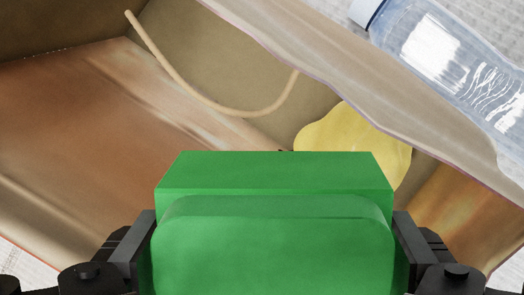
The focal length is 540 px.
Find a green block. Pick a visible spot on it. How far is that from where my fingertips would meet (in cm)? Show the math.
Where the fingertips would meet: at (275, 243), depth: about 15.6 cm
Green block: at (214, 246), depth: about 12.5 cm
Ahead = object depth - fingertip depth = 12.5 - 15.6 = -3.1 cm
Right of the fingertips: about -1.4 cm
Down from the fingertips: about -0.1 cm
Straight-line distance = sqrt(ahead^2 + right^2 + down^2) = sqrt((-3.1)^2 + (-1.4)^2 + (-0.1)^2) = 3.4 cm
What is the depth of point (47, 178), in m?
0.266
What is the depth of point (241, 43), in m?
0.458
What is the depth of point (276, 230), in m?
0.123
